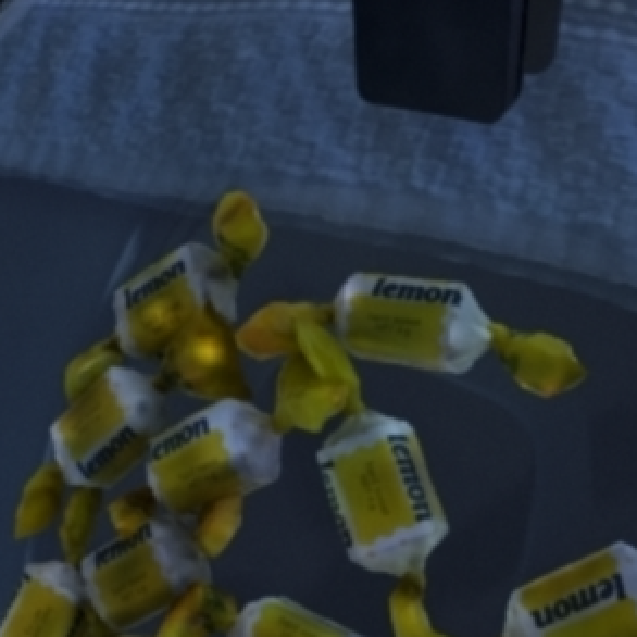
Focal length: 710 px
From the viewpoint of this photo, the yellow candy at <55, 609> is 117 millimeters away.
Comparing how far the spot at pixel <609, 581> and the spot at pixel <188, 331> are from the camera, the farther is the spot at pixel <188, 331>.
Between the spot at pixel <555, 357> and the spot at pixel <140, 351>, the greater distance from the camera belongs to the spot at pixel <140, 351>.
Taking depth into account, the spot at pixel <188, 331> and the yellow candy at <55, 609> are 56 millimeters apart.
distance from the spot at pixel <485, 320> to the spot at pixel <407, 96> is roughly 36 millimeters
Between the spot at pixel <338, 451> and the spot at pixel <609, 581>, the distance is 44 millimeters.
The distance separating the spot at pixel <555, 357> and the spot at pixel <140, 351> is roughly 71 millimeters.
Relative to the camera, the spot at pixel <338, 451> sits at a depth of 105 millimeters.
